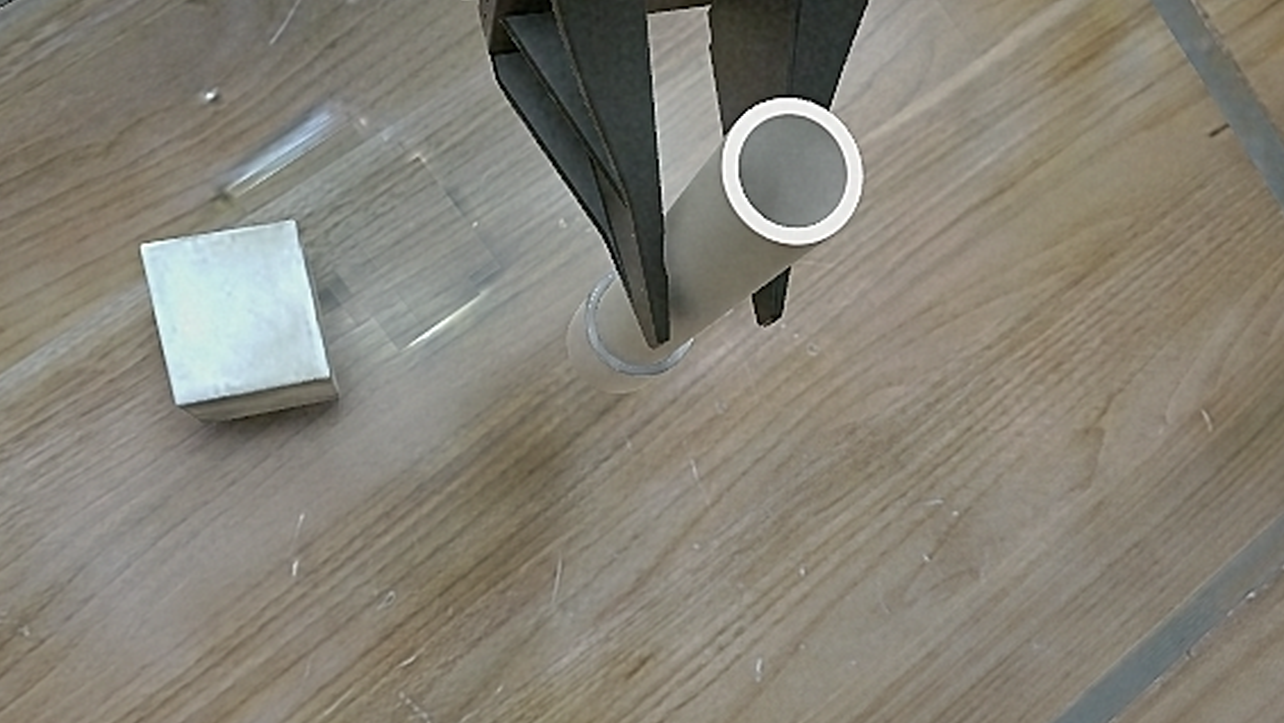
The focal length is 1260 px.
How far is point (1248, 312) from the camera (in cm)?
55.5
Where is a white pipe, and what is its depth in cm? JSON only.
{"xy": [748, 242], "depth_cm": 23.3}
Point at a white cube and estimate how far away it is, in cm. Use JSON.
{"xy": [226, 296], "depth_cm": 41.9}
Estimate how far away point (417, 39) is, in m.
0.486
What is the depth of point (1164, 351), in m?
0.545
